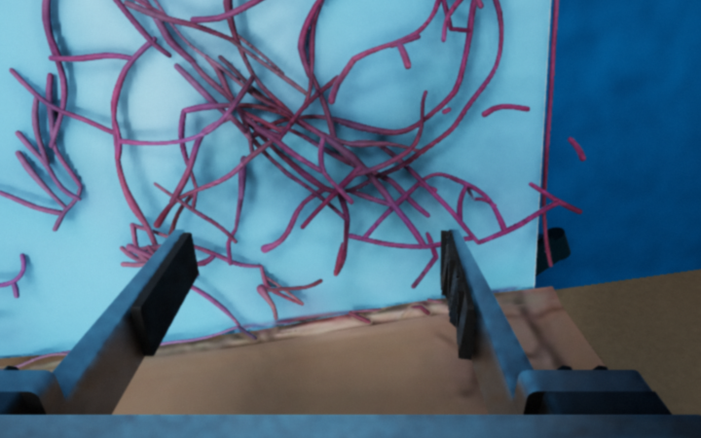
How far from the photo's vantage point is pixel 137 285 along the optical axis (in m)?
0.145

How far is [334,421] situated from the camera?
0.278 ft

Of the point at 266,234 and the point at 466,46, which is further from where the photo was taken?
the point at 266,234

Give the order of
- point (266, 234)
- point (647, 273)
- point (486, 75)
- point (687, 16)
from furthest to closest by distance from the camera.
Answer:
point (647, 273)
point (687, 16)
point (266, 234)
point (486, 75)

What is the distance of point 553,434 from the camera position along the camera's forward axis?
3.22 inches

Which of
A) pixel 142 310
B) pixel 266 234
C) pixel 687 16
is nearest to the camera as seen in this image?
pixel 142 310

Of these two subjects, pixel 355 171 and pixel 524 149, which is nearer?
pixel 355 171

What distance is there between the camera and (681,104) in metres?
0.999

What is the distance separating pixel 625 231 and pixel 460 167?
43.08 inches

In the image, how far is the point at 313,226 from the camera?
0.255 metres

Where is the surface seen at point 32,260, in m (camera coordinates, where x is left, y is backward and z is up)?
(0.175, -0.256, -0.023)

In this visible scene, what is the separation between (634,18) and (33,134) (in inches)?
41.68

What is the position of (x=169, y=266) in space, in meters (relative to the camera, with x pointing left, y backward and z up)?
(0.061, -0.157, -0.016)

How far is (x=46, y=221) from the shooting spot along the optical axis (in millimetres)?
246

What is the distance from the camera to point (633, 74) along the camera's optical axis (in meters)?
0.964

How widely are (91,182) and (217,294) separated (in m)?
0.090

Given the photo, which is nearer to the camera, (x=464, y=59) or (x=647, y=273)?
(x=464, y=59)

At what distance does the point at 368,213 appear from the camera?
253mm

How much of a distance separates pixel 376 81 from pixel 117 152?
0.127m

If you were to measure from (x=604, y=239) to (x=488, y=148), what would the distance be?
1.072 meters

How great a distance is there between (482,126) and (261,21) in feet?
0.386

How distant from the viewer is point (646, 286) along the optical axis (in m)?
0.274

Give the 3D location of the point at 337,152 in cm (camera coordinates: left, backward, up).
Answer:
(0.7, -23.7, 3.4)
